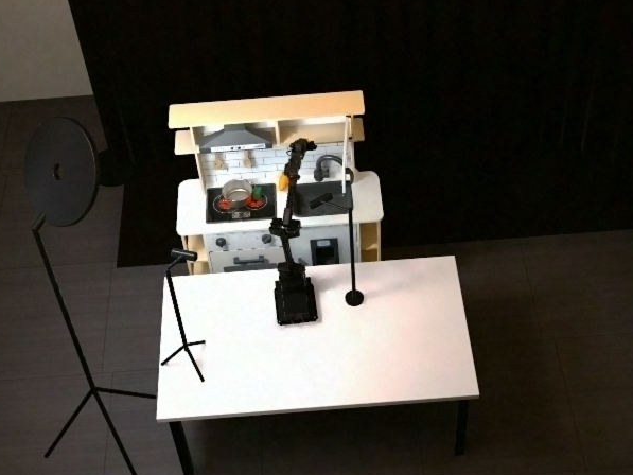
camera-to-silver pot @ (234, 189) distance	430 centimeters
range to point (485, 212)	490 centimeters
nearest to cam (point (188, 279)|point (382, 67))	Point (188, 279)
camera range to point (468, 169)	509 centimeters
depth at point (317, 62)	492 centimeters
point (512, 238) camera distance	480 centimeters
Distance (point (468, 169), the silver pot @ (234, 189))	131 centimeters
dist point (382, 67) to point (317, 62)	29 centimeters
